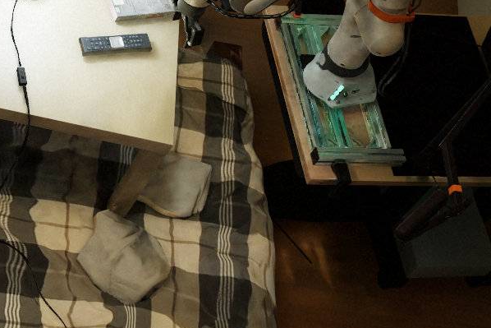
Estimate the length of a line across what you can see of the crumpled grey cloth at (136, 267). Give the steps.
Real size ≈ 23.4 cm
Edge pixels: (88, 240), (164, 283)
Apparent size = sqrt((164 - 88)^2 + (283 - 240)^2) = 87 px
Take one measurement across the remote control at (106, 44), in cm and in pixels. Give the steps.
Real size ≈ 19.1 cm
Edge pixels: (80, 46), (150, 42)
Apparent size = sqrt((150 - 80)^2 + (46 - 42)^2) = 70 px
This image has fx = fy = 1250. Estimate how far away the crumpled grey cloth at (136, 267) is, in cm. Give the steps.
Distance from the camera = focal length * real size / apparent size = 1250 * 23.4 / 87 = 336.2 cm
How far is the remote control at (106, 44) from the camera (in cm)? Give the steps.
Distance from the camera = focal length * real size / apparent size = 1250 * 19.1 / 70 = 341.1 cm
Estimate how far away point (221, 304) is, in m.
3.46
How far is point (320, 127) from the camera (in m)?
3.54
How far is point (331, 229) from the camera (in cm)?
445.8
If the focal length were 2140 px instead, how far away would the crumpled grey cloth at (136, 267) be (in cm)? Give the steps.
Distance from the camera = focal length * real size / apparent size = 2140 * 23.4 / 87 = 575.6 cm
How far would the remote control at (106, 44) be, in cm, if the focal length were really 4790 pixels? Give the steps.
Distance from the camera = focal length * real size / apparent size = 4790 * 19.1 / 70 = 1307.0 cm
